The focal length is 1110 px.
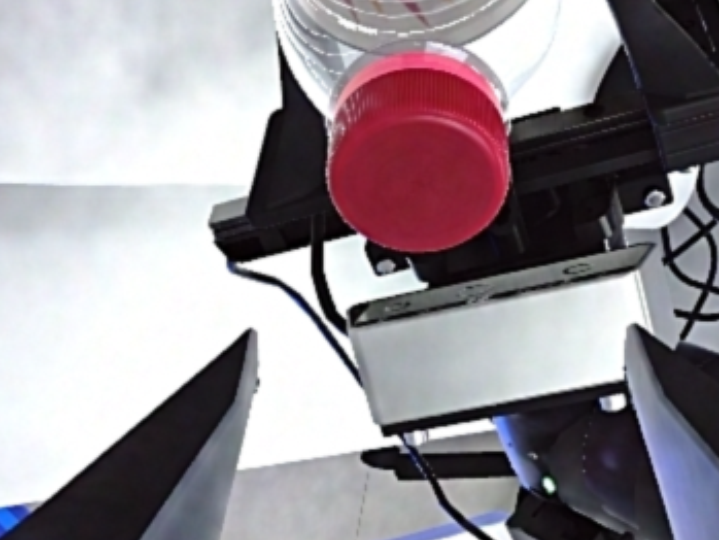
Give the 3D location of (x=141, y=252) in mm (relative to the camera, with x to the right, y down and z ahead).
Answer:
(-91, -8, 471)

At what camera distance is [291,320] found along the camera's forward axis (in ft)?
1.74

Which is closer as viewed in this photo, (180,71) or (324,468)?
(180,71)

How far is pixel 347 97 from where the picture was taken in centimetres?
18.7

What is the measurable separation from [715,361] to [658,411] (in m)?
0.20

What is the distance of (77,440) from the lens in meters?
0.47

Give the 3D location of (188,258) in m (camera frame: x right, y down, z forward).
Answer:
(-0.074, -0.005, 0.486)

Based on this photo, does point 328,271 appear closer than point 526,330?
No

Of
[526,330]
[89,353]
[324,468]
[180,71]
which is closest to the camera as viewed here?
[526,330]

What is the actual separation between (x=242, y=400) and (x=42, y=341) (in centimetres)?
34.2

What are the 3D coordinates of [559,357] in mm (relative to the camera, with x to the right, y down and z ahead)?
(42, 18, 233)

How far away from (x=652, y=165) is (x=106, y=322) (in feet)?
0.82

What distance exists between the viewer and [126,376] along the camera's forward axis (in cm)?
48.2

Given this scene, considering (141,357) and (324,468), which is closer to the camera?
(141,357)

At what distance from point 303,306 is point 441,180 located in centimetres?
23.5

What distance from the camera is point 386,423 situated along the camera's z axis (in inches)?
9.67

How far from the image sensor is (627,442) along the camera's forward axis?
319 millimetres

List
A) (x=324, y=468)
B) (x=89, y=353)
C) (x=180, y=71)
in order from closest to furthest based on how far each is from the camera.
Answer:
(x=180, y=71) < (x=89, y=353) < (x=324, y=468)

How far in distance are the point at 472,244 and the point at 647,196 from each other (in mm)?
50

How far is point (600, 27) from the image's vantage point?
0.54m

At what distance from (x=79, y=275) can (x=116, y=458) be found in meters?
0.35

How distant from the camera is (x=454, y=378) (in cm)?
24.0

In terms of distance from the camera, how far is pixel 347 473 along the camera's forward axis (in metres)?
1.66
